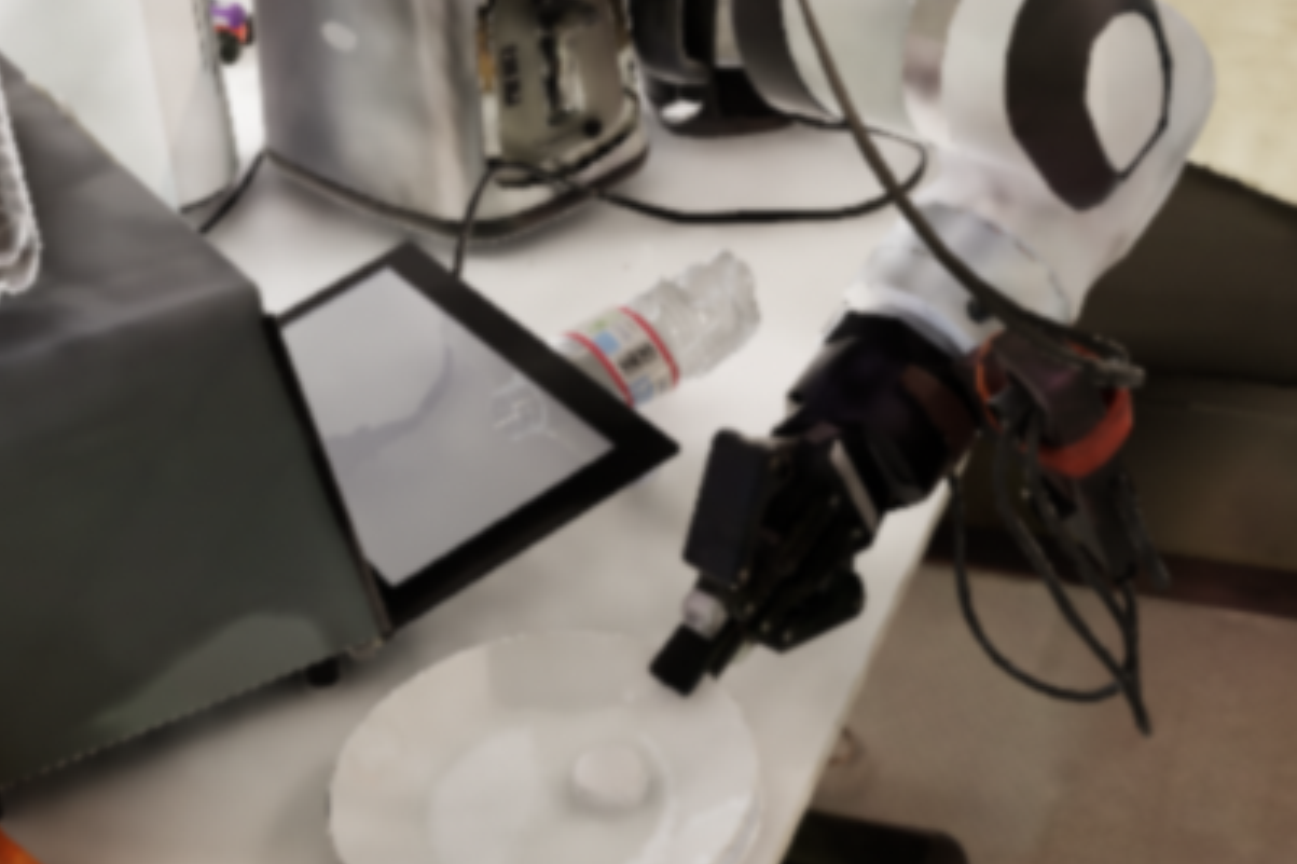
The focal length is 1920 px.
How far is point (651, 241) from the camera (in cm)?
120.1
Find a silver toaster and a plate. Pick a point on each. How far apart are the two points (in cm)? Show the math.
Silver toaster: at (418, 1), depth ≈ 112.6 cm
Plate: at (412, 807), depth ≈ 77.0 cm
Gap across the image ≈ 43.4 cm
Depth gap = 112.6 - 77.0 = 35.6 cm
Straight-line distance = √(gap across the image² + depth gap²) = √(43.4² + 35.6²) = 56.1 cm
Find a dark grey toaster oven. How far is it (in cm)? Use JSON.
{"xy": [72, 432], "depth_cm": 72.4}
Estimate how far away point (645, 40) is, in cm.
121.8
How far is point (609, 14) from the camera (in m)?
1.194
